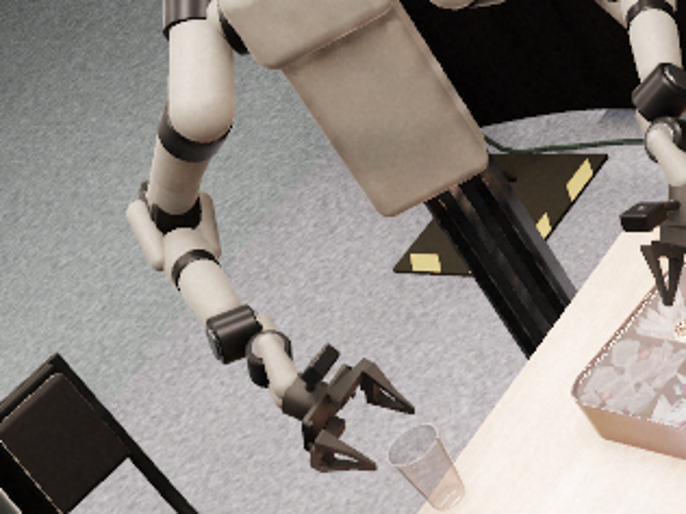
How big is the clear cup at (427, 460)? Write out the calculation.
True span ≈ 10.8 cm
Edge pixels: (400, 433), (463, 496)
Apparent span = √((463 − 400)² + (496 − 433)²) = 89 px
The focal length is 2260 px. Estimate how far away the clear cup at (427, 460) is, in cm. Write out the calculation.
Depth = focal length × true span / apparent span = 2260 × 10.8 / 89 = 274.2 cm
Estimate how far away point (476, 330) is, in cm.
421.3
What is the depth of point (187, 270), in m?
2.948
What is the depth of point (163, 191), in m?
2.990
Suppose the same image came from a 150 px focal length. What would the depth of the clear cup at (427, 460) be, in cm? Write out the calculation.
Depth = focal length × true span / apparent span = 150 × 10.8 / 89 = 18.2 cm
